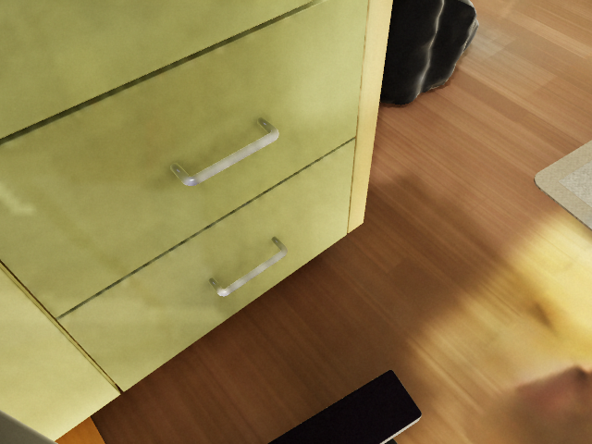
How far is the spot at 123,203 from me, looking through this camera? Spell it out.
Forty-six centimetres
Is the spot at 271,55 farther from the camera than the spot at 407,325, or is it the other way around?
The spot at 407,325
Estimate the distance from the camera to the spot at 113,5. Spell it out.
Thirty-four centimetres
